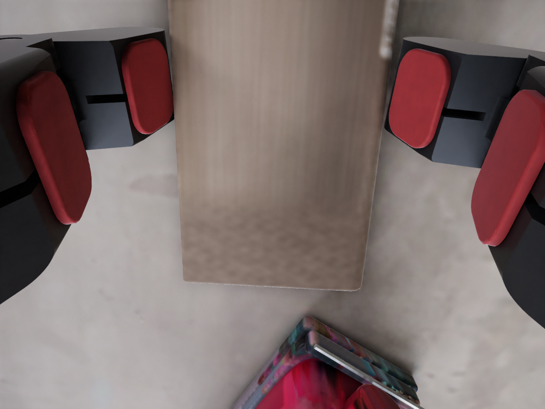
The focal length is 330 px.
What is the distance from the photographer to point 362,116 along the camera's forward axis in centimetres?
14.8

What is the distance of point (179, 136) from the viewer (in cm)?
15.4

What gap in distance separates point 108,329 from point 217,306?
3.10 inches

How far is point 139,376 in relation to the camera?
0.24m

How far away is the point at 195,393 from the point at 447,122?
0.24 m

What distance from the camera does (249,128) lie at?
0.498ft

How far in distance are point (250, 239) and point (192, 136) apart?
5.8 centimetres

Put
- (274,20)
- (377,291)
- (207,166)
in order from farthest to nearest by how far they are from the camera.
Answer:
(377,291), (207,166), (274,20)

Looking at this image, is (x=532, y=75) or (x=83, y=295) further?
(x=83, y=295)

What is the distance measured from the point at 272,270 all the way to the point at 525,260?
120 millimetres

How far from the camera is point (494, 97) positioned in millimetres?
110

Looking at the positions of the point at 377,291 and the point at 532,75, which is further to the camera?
the point at 377,291

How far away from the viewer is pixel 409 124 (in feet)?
0.43

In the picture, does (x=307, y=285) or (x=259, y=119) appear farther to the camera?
(x=307, y=285)

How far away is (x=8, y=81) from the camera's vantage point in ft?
0.21

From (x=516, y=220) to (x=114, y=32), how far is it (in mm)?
148

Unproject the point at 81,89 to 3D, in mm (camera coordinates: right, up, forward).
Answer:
(-67, 40, 116)

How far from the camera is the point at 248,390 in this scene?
23.2cm

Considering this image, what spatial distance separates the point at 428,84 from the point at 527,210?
6.9 cm

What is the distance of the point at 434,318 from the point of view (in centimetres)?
21.4

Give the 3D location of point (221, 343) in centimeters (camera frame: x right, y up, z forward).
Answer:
(-3.5, -9.5, 22.6)

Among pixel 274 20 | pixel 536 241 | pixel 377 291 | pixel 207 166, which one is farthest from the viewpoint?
pixel 377 291

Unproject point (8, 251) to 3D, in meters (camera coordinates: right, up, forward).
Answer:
(-0.053, -0.009, 0.066)
